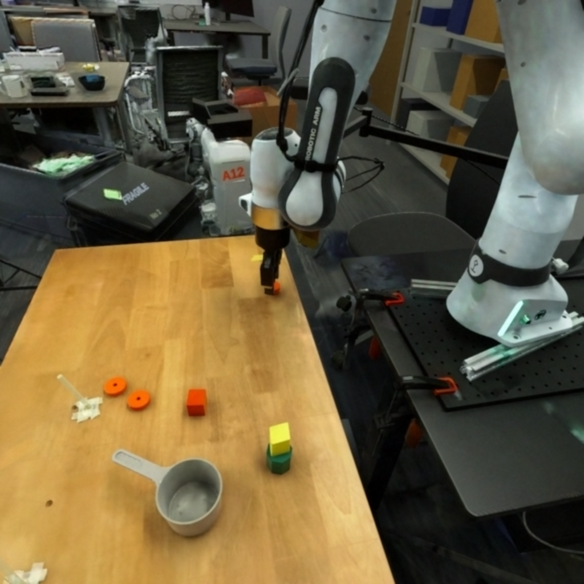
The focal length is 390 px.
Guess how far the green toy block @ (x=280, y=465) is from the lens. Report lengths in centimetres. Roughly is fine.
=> 58 cm.
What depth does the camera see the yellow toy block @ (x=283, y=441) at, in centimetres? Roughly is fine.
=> 57 cm.
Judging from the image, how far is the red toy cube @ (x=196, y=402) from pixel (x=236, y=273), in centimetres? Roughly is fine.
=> 41 cm.
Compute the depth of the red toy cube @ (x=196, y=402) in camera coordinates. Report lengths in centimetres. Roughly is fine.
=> 66 cm.
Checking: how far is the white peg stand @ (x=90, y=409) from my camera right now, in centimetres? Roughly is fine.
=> 67 cm.
